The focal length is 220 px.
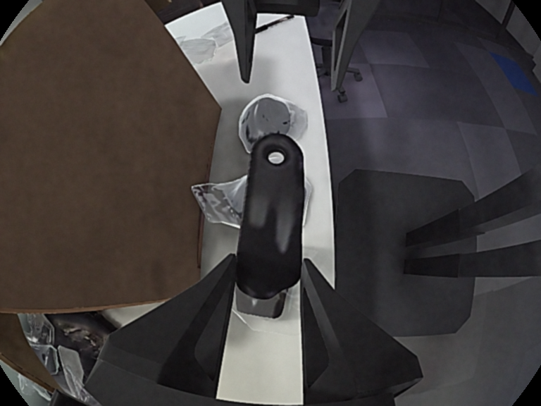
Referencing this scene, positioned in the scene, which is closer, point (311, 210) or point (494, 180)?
point (311, 210)

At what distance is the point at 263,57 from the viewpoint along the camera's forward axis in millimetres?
383

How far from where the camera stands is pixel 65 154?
0.105 m

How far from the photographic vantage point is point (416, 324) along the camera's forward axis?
561mm

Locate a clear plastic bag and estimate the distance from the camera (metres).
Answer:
(219, 32), 0.431 metres

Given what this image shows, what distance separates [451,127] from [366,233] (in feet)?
3.227

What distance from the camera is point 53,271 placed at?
87mm

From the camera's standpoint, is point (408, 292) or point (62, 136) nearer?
point (62, 136)

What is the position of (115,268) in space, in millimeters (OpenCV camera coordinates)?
(-134, 57, 149)

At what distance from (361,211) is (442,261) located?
0.370 m

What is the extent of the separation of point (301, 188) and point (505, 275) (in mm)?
350

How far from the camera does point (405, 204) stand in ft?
2.268

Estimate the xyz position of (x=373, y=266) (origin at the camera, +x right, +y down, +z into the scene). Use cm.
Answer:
(35.3, 21.6, 66.6)

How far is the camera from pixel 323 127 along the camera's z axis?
0.303m

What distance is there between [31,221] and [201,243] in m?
0.229

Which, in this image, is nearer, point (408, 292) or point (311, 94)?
point (311, 94)

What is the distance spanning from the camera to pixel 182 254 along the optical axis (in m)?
0.251

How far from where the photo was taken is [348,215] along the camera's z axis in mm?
736
